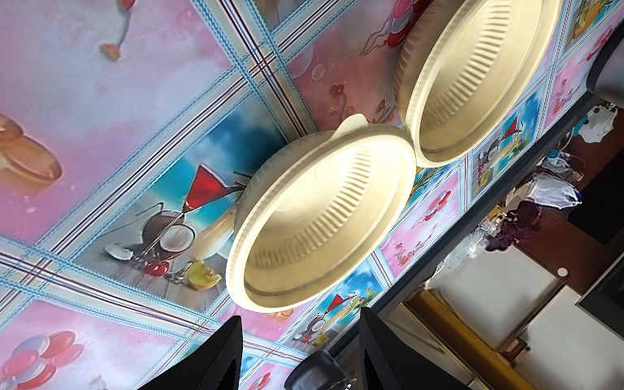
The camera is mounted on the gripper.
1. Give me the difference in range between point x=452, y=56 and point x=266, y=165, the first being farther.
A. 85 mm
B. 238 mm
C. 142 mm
A
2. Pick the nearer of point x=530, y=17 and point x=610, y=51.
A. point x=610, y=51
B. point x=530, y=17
B
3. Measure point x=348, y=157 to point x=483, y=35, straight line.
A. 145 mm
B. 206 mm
A
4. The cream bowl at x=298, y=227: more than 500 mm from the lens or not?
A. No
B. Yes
A
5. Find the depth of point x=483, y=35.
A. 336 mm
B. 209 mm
A
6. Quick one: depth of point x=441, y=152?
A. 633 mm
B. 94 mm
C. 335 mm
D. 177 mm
C
